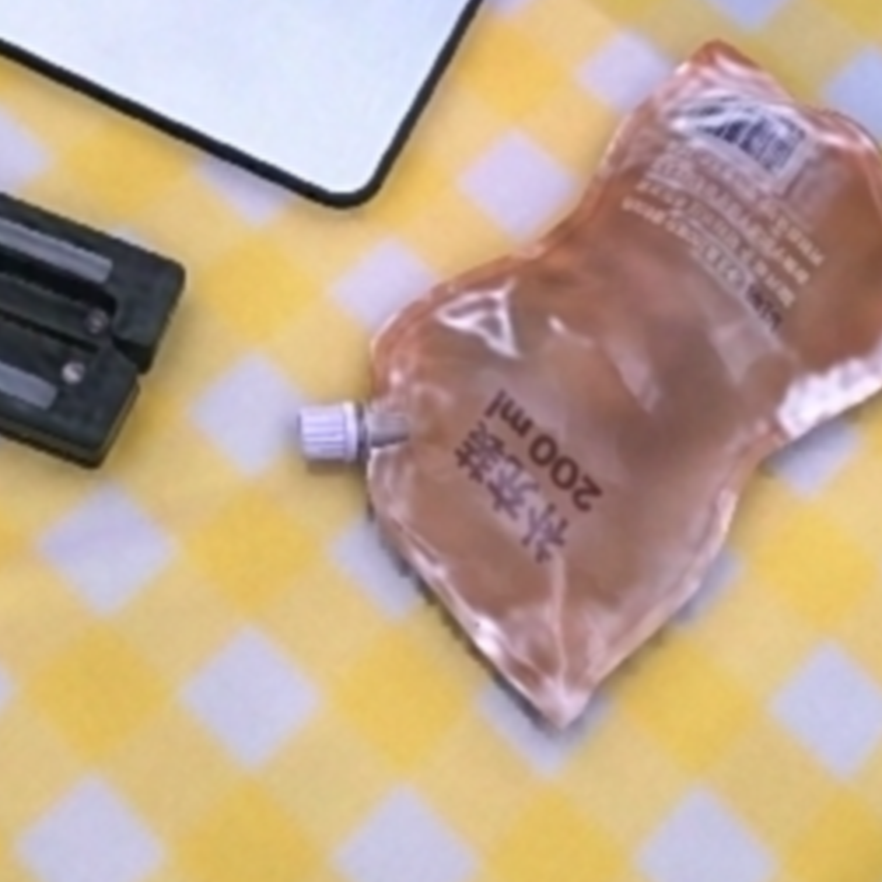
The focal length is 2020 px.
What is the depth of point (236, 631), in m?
0.527
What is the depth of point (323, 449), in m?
0.541
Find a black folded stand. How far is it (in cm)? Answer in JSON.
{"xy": [68, 372], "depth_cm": 54.0}
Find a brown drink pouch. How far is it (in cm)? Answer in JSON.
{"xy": [526, 512], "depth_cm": 53.6}
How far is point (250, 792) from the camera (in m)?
0.509
